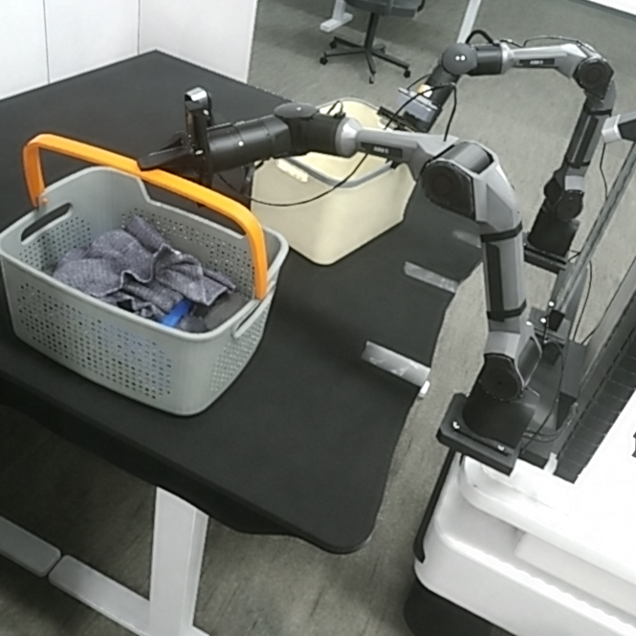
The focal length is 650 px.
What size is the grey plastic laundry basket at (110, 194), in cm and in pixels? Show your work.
Actual size: about 39.5 cm
Edge pixels: (2, 232), (263, 327)
Apparent size = sqrt((263 - 2)^2 + (327 - 232)^2) = 278 px
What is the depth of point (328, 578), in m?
1.56
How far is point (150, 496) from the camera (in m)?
1.63
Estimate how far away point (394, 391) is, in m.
1.06
